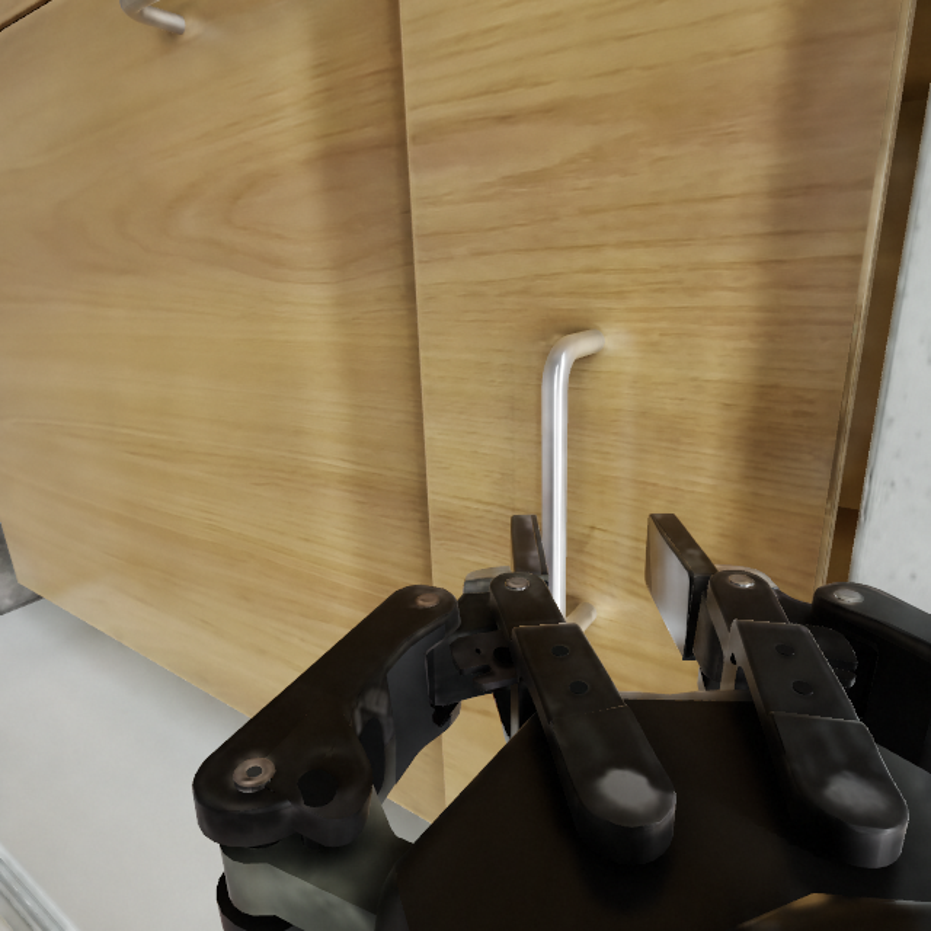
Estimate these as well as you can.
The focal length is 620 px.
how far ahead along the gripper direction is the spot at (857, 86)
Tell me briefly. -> Approximately 0.6in.
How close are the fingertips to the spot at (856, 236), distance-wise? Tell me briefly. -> About 4.1in.
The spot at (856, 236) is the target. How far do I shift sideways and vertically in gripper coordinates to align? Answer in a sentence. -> Shift 2.5in right and 3.2in up.
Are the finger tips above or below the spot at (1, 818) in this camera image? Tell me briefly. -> In the camera image, the finger tips are above the spot at (1, 818).
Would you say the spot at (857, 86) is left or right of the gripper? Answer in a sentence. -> That's right.
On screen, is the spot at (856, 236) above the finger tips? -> Yes.
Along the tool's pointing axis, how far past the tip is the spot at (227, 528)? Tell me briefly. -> Estimated 7.8in.
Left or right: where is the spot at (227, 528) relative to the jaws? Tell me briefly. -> Left for the spot at (227, 528).
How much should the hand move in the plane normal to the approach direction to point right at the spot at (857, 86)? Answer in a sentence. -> Go 2.4in right and 4.5in up.
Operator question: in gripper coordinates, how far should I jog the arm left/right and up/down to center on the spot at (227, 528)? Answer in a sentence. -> Move 7.4in left and 3.3in down.
